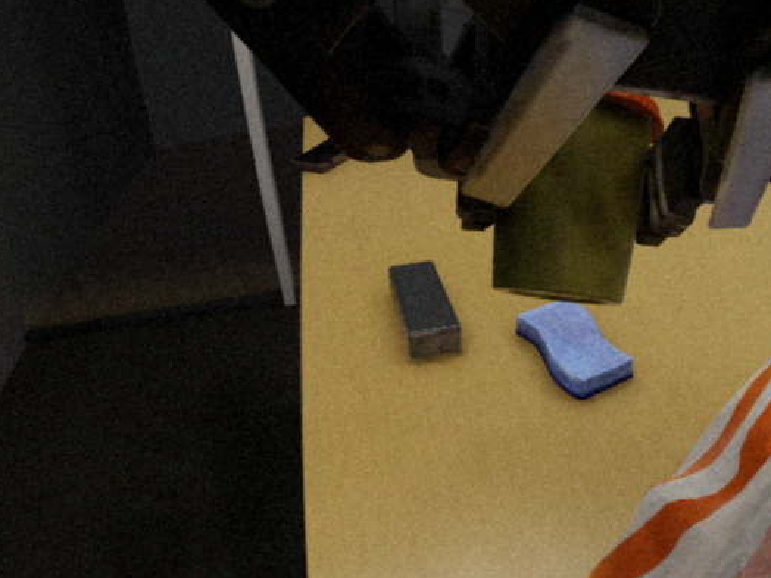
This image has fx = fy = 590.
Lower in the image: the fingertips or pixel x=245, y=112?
the fingertips
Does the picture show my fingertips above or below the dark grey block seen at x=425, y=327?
above
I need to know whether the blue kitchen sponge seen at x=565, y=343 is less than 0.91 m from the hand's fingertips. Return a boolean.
true
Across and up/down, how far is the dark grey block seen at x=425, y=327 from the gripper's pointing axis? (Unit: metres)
left 0.044 m, up 0.044 m
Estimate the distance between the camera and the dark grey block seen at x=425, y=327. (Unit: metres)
0.539 m
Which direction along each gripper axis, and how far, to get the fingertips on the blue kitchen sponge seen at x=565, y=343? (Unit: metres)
right 0.084 m, up 0.024 m, forward 0.364 m
